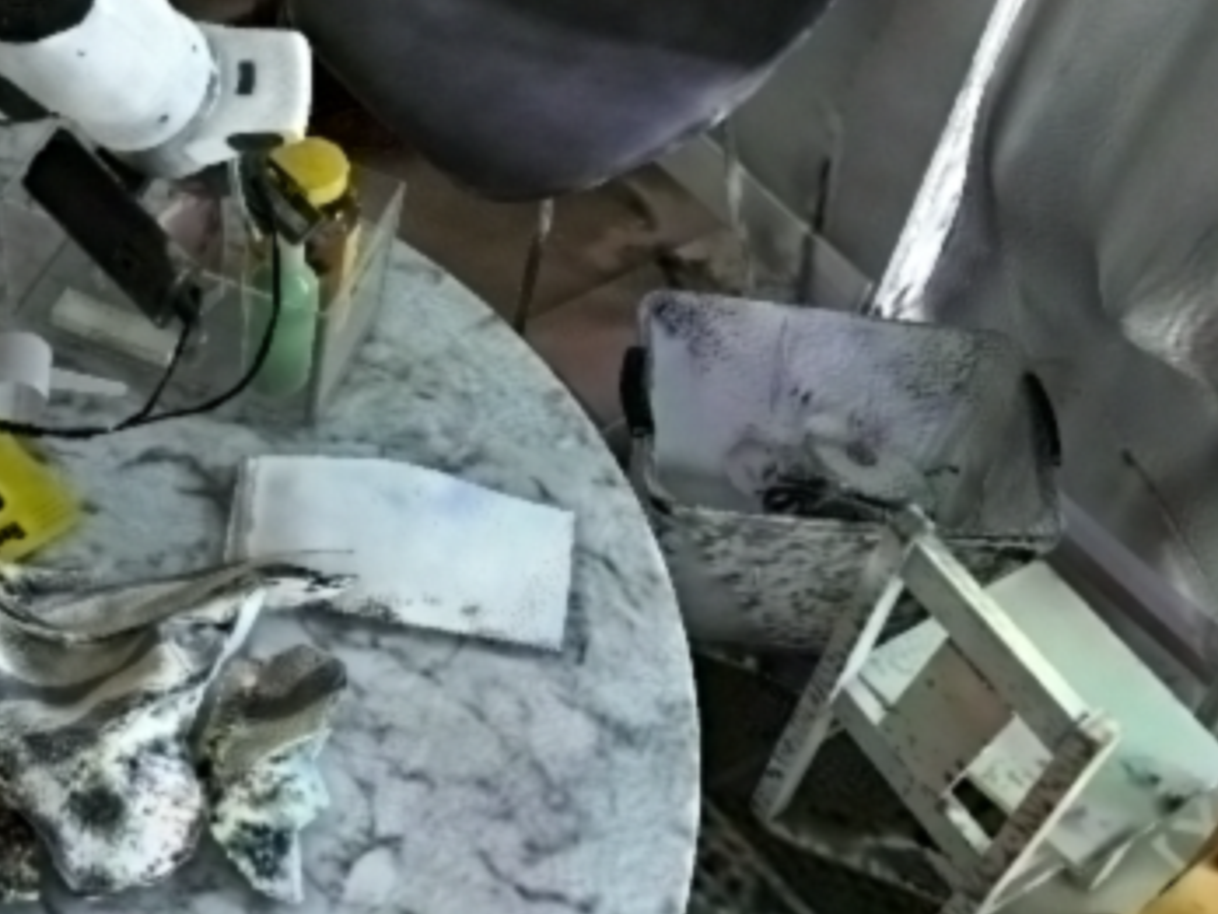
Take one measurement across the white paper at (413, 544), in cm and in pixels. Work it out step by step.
Physical span ≈ 23.6 cm
Edges: (231, 511), (570, 574)
Span in pixels = √((570 - 231)² + (574 - 511)²) = 345 px
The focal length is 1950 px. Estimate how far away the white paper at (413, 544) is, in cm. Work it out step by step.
Depth = focal length · physical span / span in pixels = 1950 · 23.6 / 345 = 133.4 cm
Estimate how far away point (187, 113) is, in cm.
108.8
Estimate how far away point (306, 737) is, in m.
1.190
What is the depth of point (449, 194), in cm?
266.5
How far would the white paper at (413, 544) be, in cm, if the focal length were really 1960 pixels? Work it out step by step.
Depth = focal length · physical span / span in pixels = 1960 · 23.6 / 345 = 134.1 cm
